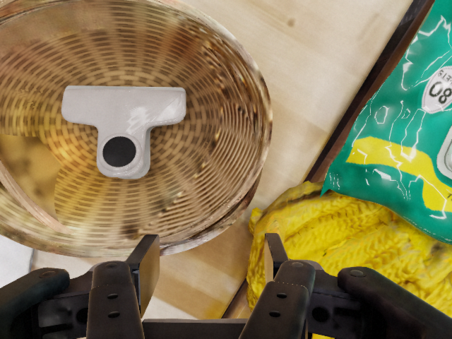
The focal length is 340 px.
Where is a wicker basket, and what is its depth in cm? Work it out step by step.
Pixel: (30, 157)
Edges: (6, 189), (56, 180)
Size in pixels = sqrt((56 - 6)^2 + (189 - 180)^2) = 51 px
Physical size ≈ 3.5 cm
Distance = focal length * physical size / size in pixels = 340 * 3.5 / 51 = 23.3 cm
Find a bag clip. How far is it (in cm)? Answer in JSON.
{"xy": [130, 146], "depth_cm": 23.4}
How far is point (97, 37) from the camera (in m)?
0.23
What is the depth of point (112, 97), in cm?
24.5
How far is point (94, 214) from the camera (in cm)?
25.6
